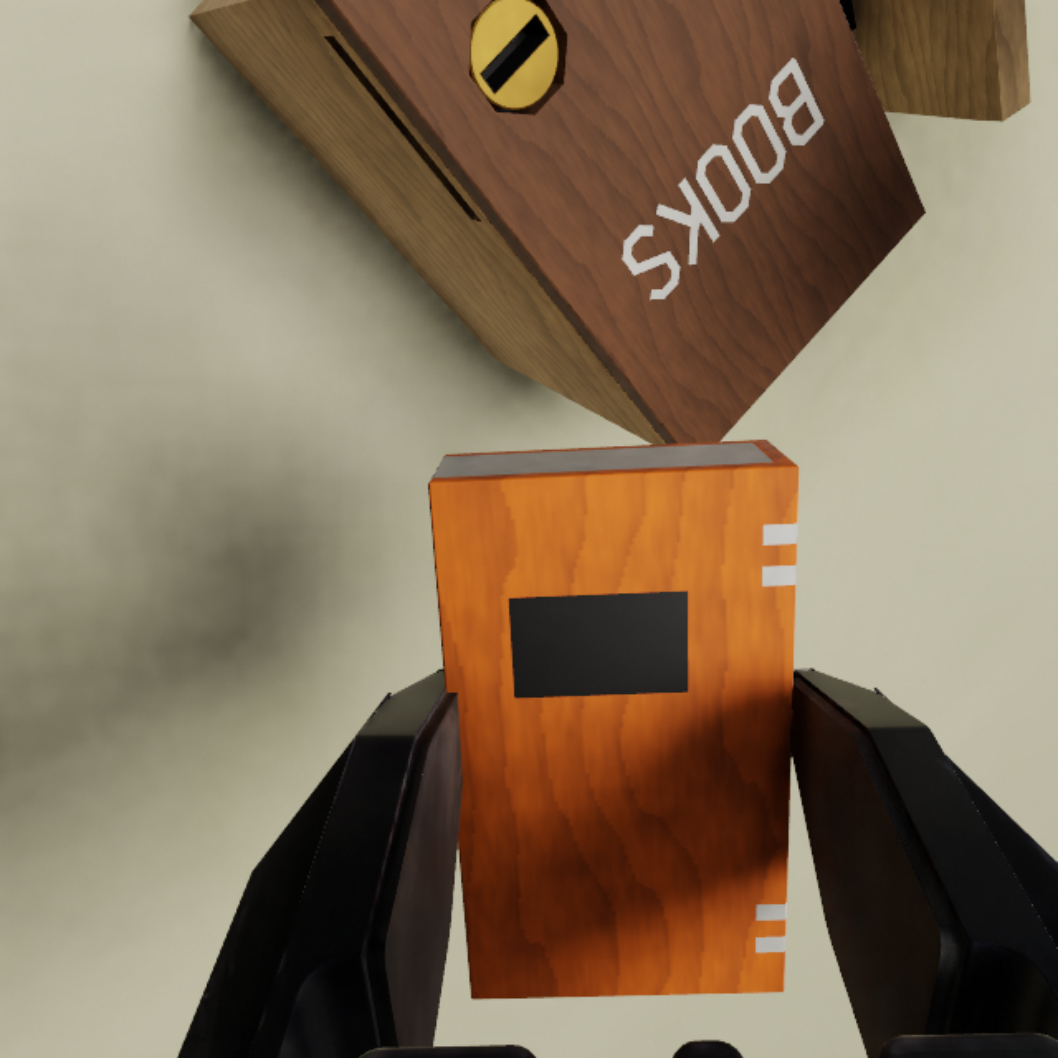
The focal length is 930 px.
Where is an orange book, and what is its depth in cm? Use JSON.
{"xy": [622, 619], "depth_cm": 11.0}
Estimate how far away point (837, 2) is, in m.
0.170
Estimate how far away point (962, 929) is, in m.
0.070
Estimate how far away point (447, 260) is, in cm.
21.2
